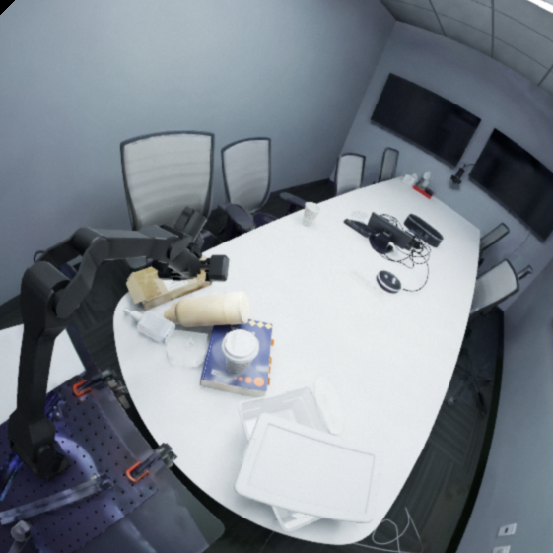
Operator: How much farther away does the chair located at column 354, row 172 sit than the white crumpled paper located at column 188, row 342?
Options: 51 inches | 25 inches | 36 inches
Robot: 51 inches
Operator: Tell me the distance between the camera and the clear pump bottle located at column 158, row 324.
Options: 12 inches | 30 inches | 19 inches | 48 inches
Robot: 30 inches
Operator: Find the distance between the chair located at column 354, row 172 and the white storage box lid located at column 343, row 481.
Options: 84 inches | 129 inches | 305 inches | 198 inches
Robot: 84 inches
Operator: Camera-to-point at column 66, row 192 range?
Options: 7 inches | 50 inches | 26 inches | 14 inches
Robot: 50 inches
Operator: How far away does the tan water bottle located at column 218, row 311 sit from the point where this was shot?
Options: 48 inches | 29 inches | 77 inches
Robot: 29 inches
